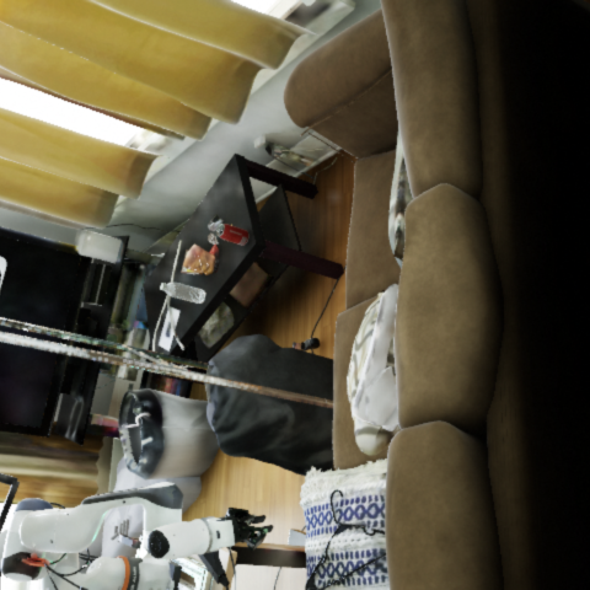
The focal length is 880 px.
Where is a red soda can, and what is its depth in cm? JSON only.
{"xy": [229, 231], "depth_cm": 350.5}
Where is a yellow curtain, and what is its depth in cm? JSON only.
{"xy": [95, 184], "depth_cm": 380.6}
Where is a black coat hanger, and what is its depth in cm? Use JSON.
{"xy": [311, 579], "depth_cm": 244.2}
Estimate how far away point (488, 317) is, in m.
1.897
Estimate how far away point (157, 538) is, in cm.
212.0
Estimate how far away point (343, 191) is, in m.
3.909
